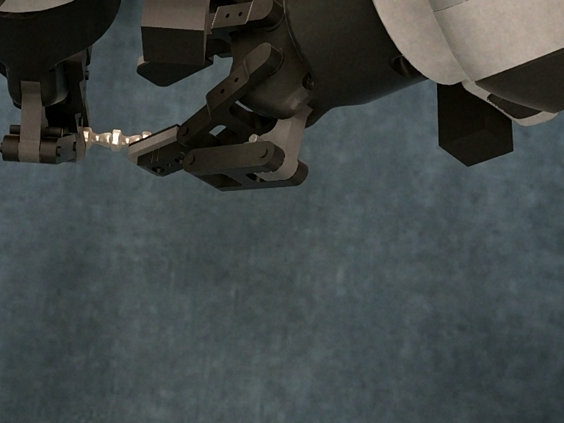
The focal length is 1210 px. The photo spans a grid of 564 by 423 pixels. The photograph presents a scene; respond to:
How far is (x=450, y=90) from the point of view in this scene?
0.568 meters

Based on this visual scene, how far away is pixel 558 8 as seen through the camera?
363mm

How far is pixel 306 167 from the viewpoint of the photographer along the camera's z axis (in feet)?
1.807

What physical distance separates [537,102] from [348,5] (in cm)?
13.3

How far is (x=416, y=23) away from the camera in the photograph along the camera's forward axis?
489 mm

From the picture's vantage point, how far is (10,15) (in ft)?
1.611

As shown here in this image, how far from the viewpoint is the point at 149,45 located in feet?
1.607

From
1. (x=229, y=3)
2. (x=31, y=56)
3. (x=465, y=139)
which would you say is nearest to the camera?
(x=31, y=56)

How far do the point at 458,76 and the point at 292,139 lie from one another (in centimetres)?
8.1

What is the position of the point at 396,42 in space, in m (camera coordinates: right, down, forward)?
(0.047, -0.070, 0.498)

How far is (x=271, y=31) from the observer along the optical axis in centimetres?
56.9

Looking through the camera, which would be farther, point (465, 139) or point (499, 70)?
point (465, 139)

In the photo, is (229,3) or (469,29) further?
(229,3)

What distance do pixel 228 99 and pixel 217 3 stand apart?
75 millimetres

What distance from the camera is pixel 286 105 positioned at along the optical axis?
54.4 centimetres

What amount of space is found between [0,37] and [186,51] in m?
0.080

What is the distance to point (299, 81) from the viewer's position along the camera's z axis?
0.542 meters

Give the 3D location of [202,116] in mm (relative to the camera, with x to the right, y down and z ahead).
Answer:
(-38, -46, 579)

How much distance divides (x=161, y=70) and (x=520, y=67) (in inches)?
11.48

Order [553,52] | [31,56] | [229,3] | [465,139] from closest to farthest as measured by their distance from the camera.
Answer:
1. [553,52]
2. [31,56]
3. [465,139]
4. [229,3]

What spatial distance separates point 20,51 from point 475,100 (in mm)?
205

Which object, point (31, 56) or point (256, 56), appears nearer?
point (31, 56)

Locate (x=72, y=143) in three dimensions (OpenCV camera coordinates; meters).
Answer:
(-0.102, -0.033, 0.589)
